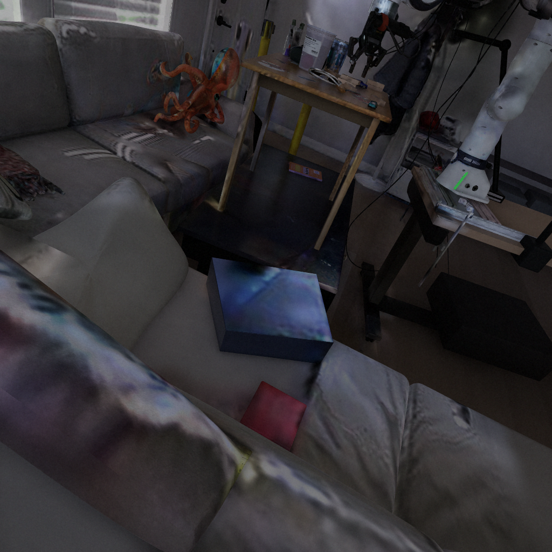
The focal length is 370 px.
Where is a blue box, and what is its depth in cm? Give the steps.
Pixel: (246, 310)
Edge pixels: (209, 303), (327, 318)
Apparent span = sqrt((327 - 209)^2 + (318 - 303)^2) = 119 px
Actual span: about 34.0 cm
Depth = focal length * actual span / apparent span = 370 * 34.0 / 119 = 105.7 cm
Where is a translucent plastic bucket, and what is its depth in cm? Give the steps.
Pixel: (316, 42)
Edge pixels: (303, 45), (327, 55)
Apparent span = sqrt((327 - 303)^2 + (55 - 45)^2) = 26 px
Actual span: about 9.6 cm
Depth = focal length * actual span / apparent span = 370 * 9.6 / 26 = 136.6 cm
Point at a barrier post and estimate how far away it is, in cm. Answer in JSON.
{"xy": [292, 151], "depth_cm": 260.9}
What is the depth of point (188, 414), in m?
0.477
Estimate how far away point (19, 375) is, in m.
0.398
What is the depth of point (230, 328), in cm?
94.4
